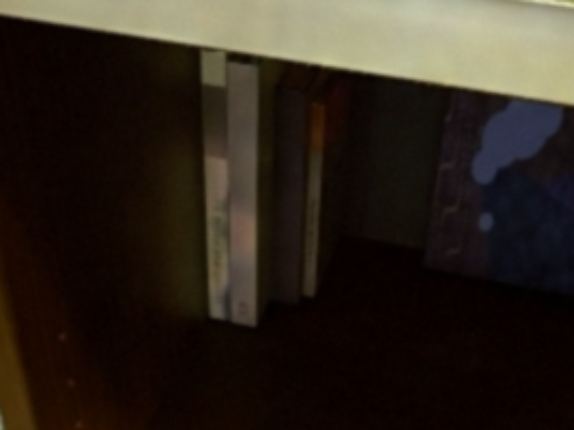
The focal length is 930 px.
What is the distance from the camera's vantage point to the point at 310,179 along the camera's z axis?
0.647 metres

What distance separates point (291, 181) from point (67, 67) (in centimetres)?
24.7

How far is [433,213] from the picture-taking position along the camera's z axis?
2.353ft

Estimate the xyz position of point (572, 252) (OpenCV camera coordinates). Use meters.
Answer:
(0.218, 0.029, 0.699)

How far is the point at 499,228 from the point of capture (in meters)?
0.707

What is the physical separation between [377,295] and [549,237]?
138 mm

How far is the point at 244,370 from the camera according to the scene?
644 mm

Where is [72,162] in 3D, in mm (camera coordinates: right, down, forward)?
(-99, -24, 434)

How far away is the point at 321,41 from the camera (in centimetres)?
26.4

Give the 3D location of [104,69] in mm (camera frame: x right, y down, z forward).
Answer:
(-87, -68, 451)

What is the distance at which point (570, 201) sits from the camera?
68.0 centimetres

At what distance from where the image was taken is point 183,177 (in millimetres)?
588

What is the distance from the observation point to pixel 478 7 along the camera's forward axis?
0.804ft

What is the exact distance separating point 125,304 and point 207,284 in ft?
0.507

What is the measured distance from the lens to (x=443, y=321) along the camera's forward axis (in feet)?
2.263

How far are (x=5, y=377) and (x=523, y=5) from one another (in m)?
0.293
